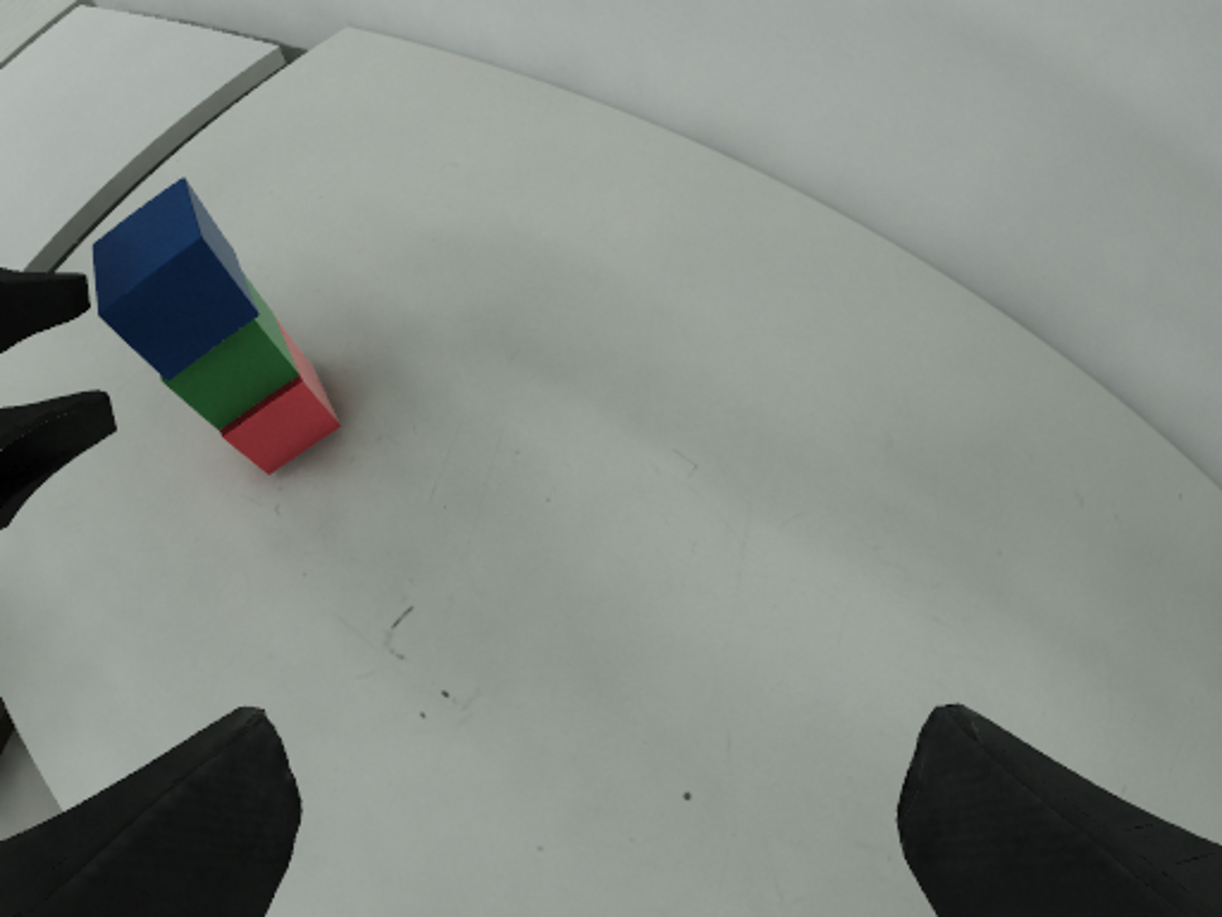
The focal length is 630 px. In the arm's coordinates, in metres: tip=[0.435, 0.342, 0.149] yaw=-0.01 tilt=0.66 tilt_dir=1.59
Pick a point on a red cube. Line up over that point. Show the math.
Red cube: pixel (301, 419)
Going straight down, the gripper lands at: (615, 742)
Gap right in the image ≈ -0.158 m
Gap up in the image ≈ 0.146 m
Image right, in the arm's axes = (cos(yaw), sin(yaw)) = (cos(-0.01), sin(-0.01)) = (1.000, -0.010)
Image up, in the arm's axes = (-sin(yaw), cos(yaw)) = (0.010, 1.000)
Move = gap right · image right + gap up · image up = -0.158 · (1.000, -0.010) + 0.146 · (0.010, 1.000) = (-0.157, 0.148) m
Target = tip + move = (0.435, 0.342) + (-0.157, 0.148) = (0.278, 0.490) m
Distance to move = √((-0.157)² + 0.148²) = 0.216 m
Already lined up (within 0.02 m)? 0.216 ≥ 0.02, so no
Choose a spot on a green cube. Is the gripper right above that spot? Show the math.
Green cube: pixel (247, 359)
Going straight down, the gripper lands at: (615, 742)
Gap right in the image ≈ -0.162 m
Gap up in the image ≈ 0.149 m
Image right, in the arm's axes = (cos(yaw), sin(yaw)) = (cos(-0.01), sin(-0.01)) = (1.000, -0.010)
Image up, in the arm's axes = (-sin(yaw), cos(yaw)) = (0.010, 1.000)
Move = gap right · image right + gap up · image up = -0.162 · (1.000, -0.010) + 0.149 · (0.010, 1.000) = (-0.161, 0.151) m
Target = tip + move = (0.435, 0.342) + (-0.161, 0.151) = (0.274, 0.493) m
Distance to move = √((-0.161)² + 0.151²) = 0.221 m
Lined up (within 0.02 m)? 0.221 ≥ 0.02, so no
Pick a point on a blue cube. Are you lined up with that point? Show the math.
Blue cube: pixel (168, 266)
Going straight down, the gripper lands at: (615, 742)
Gap right in the image ≈ -0.158 m
Gap up in the image ≈ 0.147 m
Image right, in the arm's axes = (cos(yaw), sin(yaw)) = (cos(-0.01), sin(-0.01)) = (1.000, -0.010)
Image up, in the arm's axes = (-sin(yaw), cos(yaw)) = (0.010, 1.000)
Move = gap right · image right + gap up · image up = -0.158 · (1.000, -0.010) + 0.147 · (0.010, 1.000) = (-0.157, 0.149) m
Target = tip + move = (0.435, 0.342) + (-0.157, 0.149) = (0.278, 0.491) m
Distance to move = √((-0.157)² + 0.149²) = 0.216 m
Lined up (within 0.02 m)? 0.216 ≥ 0.02, so no
